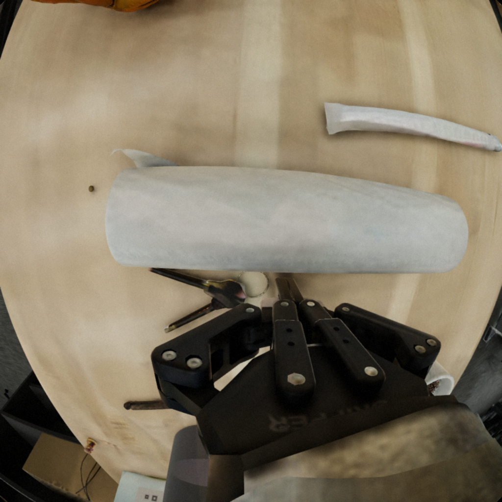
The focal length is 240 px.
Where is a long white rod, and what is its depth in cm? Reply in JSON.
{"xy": [391, 119], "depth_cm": 12.5}
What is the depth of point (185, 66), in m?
0.122
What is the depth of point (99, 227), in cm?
15.0
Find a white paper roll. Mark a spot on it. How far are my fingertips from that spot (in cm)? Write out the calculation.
Where the fingertips would meet: pixel (282, 290), depth: about 16.8 cm
White paper roll: pixel (331, 209), depth: about 10.2 cm
Forward = object depth - fingertip depth = 10.2 - 16.8 = -6.6 cm
Right of the fingertips: about 1.3 cm
Down from the fingertips: about -4.6 cm
Distance = sqrt(forward^2 + right^2 + down^2) = sqrt((-6.6)^2 + 1.3^2 + (-4.6)^2) = 8.1 cm
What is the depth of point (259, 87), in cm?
12.9
